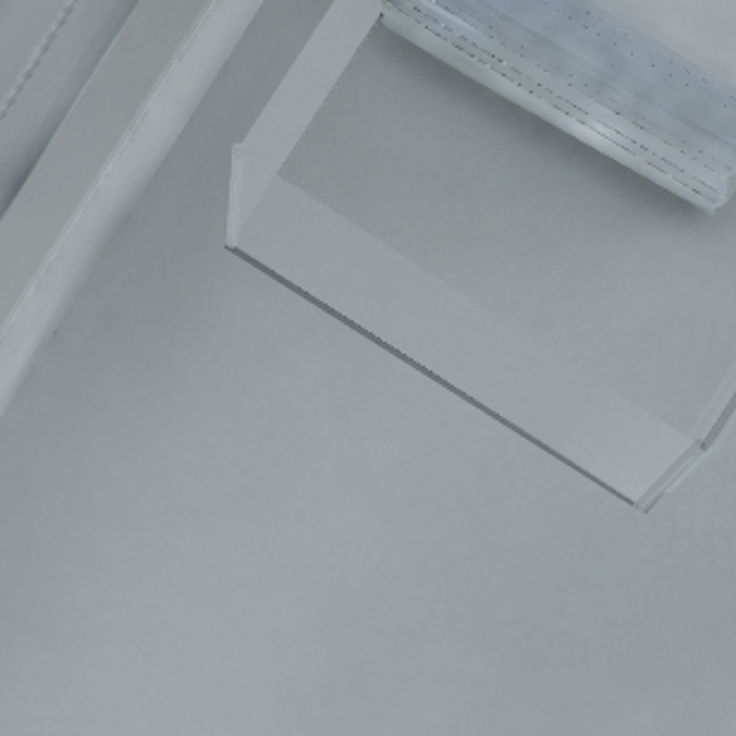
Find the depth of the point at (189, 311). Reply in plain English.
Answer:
The camera is 1.21 m from the point at (189, 311).
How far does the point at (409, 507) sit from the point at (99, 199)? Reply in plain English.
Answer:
I get 0.12 m.
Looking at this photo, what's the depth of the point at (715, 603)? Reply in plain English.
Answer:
About 1.21 m from the camera.
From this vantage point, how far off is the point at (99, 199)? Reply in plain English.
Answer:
Roughly 1.13 m from the viewpoint.
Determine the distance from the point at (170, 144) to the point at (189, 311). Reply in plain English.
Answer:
approx 0.04 m
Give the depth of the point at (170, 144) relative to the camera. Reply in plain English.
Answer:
Roughly 1.21 m from the viewpoint.
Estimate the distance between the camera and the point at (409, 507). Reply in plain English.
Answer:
Depth: 1.21 m.
